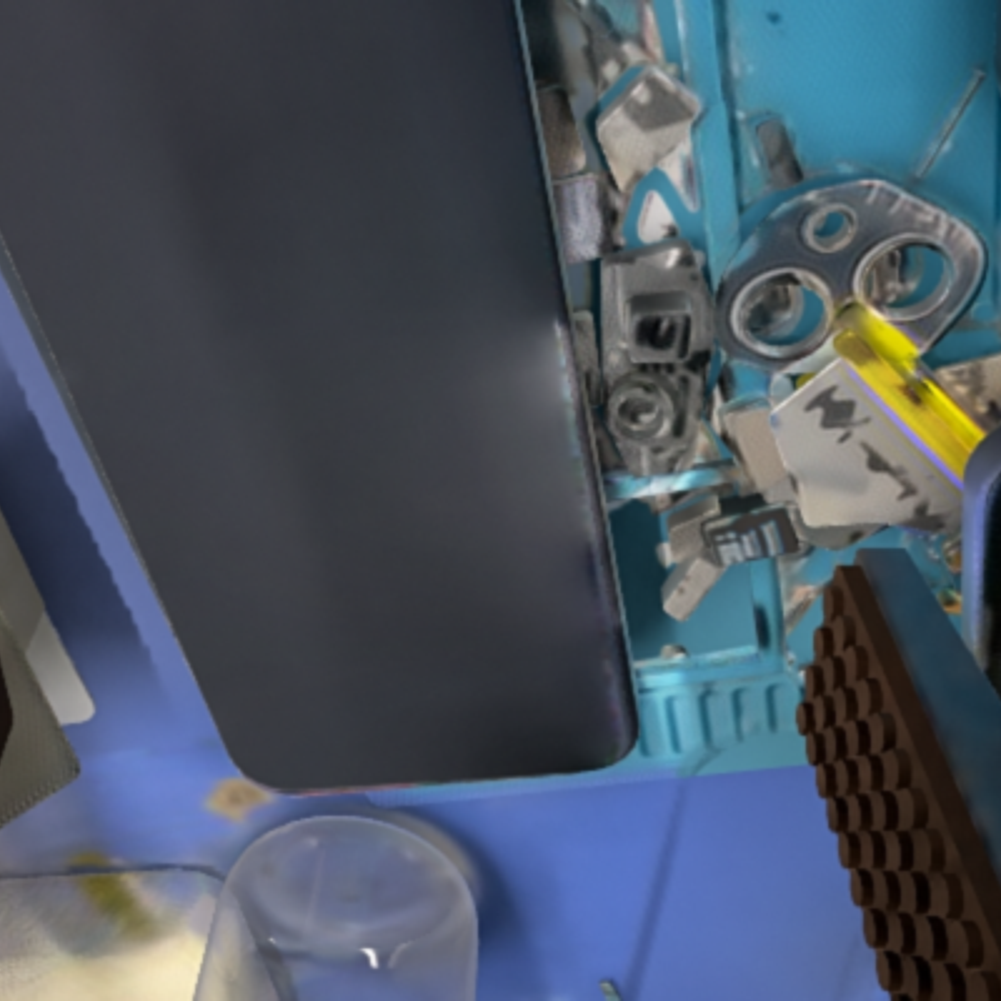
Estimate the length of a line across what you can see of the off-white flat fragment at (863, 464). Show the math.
True size ≈ 2.6 cm
Endpoints: (805, 523), (925, 403)
Size in the image = √((925 - 805)² + (523 - 403)²) = 170 px
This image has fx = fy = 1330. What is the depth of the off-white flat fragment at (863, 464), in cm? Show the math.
Depth = focal length · true size / size in the image = 1330 · 2.6 / 170 = 20.3 cm
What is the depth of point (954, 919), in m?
0.094
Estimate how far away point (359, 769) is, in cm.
23.4
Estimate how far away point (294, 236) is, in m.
0.172
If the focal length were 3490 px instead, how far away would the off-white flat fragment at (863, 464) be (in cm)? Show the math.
Depth = focal length · true size / size in the image = 3490 · 2.6 / 170 = 53.4 cm
